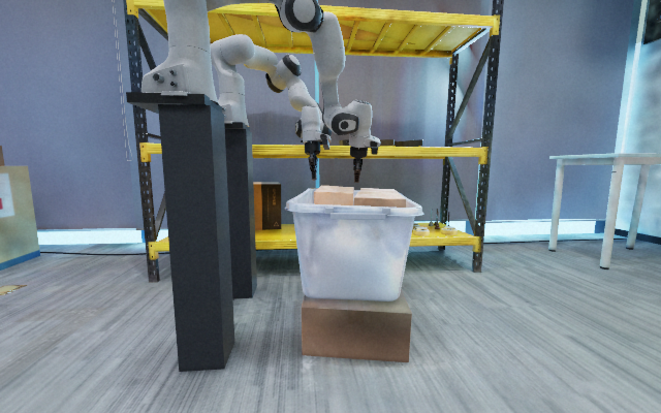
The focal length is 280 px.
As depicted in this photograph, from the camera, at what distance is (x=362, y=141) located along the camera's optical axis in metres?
1.161

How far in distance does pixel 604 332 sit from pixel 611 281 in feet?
2.426

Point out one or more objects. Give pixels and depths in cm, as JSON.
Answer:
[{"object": "white table", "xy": [583, 160], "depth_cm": 194.0}, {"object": "carton", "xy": [365, 324], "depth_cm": 93.6}, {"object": "plastic bin", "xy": [340, 268], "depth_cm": 96.2}]

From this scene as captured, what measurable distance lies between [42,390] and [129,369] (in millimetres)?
209

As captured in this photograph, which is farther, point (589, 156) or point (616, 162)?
point (589, 156)

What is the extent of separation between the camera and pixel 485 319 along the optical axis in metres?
1.215

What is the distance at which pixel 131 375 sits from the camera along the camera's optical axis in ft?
2.908

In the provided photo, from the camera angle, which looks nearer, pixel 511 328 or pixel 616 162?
pixel 511 328

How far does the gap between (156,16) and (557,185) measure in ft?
9.429

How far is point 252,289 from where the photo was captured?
1408 millimetres

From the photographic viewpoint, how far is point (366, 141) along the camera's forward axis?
1163 mm

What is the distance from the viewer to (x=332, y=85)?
1.122 meters

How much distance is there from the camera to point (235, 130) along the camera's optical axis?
1.290 metres

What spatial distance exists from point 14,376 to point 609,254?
2.900 metres

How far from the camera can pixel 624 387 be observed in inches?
33.09

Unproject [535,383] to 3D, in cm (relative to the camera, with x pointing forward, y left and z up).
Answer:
(85.6, -61.8, -53.4)

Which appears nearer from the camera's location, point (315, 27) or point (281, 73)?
point (315, 27)

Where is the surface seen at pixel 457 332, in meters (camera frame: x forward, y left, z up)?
(1.116, -0.498, -0.498)
